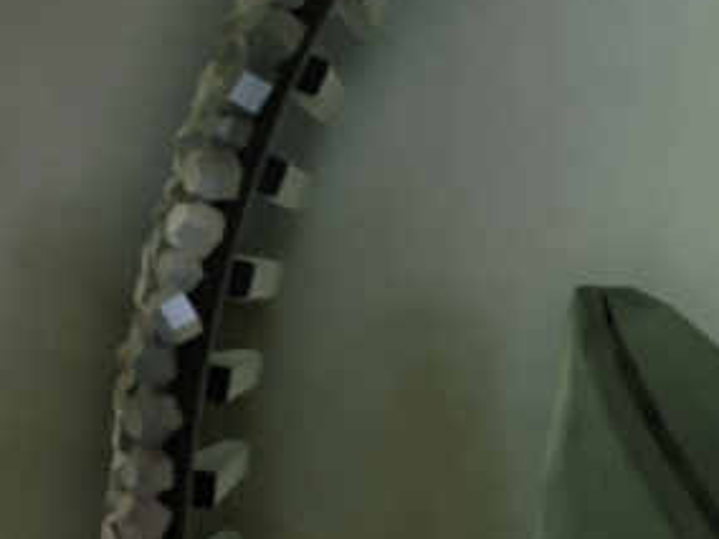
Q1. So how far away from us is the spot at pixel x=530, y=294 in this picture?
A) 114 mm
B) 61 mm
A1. A

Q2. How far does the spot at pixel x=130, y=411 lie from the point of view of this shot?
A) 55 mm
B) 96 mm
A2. B

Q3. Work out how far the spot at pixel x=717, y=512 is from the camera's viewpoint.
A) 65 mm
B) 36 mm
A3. A

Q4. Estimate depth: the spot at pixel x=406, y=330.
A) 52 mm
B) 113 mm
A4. B

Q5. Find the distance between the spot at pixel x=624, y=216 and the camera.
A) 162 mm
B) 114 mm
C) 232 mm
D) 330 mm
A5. B

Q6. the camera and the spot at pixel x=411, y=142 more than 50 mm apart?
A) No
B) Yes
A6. B

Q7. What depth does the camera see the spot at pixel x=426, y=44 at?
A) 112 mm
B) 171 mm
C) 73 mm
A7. A

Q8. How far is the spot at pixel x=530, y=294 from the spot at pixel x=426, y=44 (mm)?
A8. 16 mm

